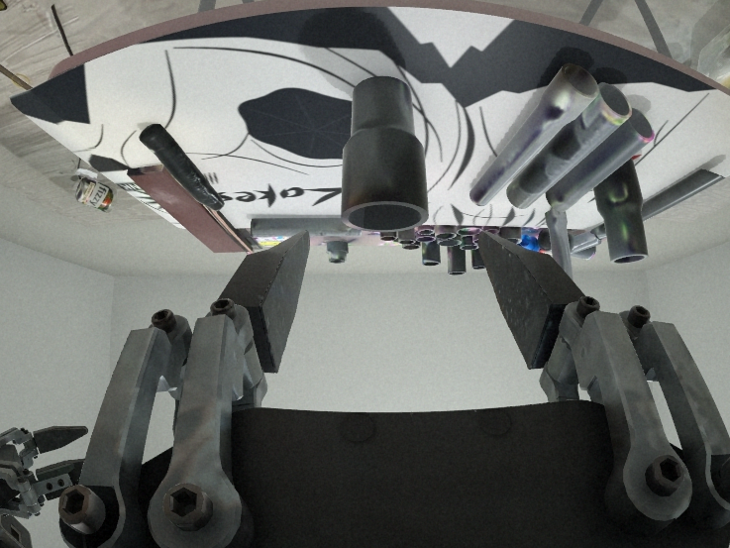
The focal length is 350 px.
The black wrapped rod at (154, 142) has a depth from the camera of 0.20 m.
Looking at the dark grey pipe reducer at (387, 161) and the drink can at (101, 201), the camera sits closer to the dark grey pipe reducer.
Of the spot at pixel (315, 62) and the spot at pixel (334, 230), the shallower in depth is the spot at pixel (315, 62).
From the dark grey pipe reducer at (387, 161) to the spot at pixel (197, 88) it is 0.12 m.
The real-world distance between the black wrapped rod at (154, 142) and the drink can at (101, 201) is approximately 0.90 m.
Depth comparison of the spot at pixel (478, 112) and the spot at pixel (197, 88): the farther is the spot at pixel (478, 112).
